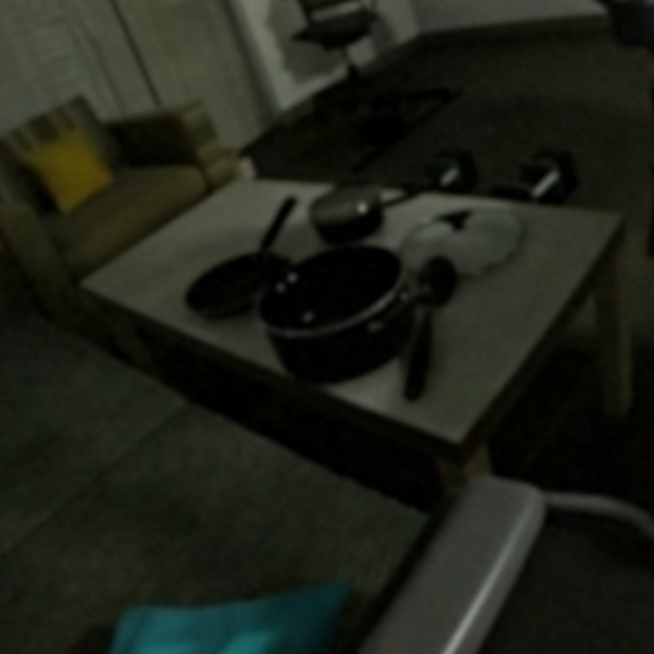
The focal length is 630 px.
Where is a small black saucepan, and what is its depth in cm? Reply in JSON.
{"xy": [347, 235], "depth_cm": 119.4}
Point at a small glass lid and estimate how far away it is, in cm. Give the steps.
Position in the image: (349, 196)
Edges: (307, 212), (379, 188)
Size in the image = sqrt((379 - 307)**2 + (212 - 188)**2) = 76 px
Actual size ~ 15.2 cm
Depth = focal length * actual size / size in the image = 630 * 15.2 / 76 = 126.0 cm
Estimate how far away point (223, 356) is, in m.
1.08
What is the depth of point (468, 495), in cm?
39.8
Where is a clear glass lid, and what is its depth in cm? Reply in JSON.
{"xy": [493, 233], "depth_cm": 101.8}
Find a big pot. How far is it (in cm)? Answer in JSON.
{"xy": [341, 306], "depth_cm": 103.4}
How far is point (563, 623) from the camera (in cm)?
32.0
